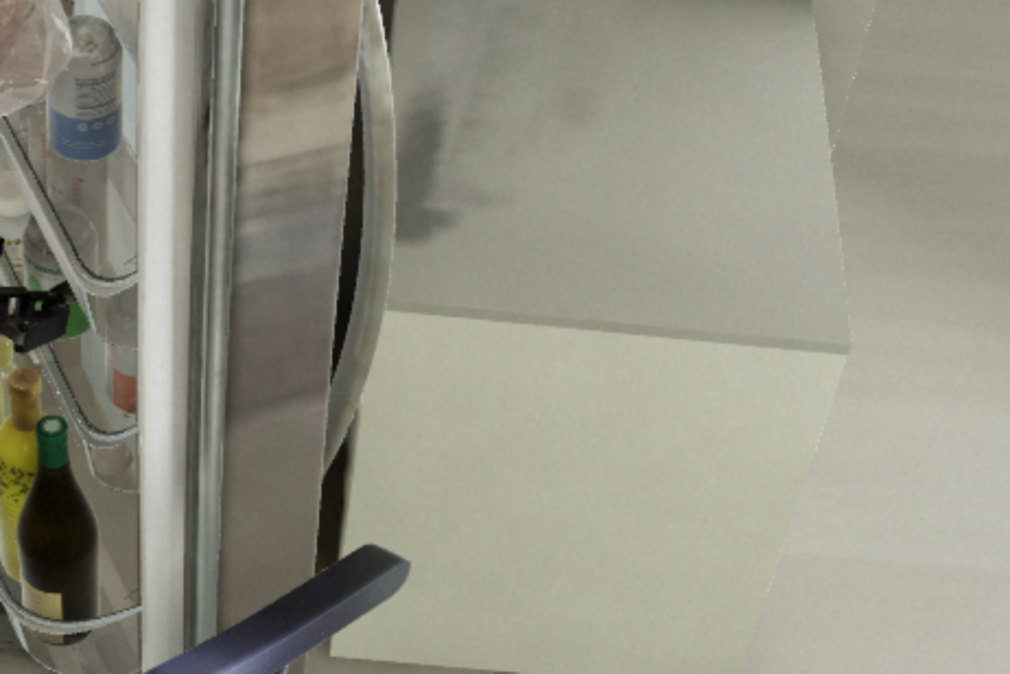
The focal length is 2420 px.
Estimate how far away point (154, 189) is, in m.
1.827
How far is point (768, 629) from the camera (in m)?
3.179
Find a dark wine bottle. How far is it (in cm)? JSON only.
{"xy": [68, 517], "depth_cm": 215.7}
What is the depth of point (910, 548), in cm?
330.1
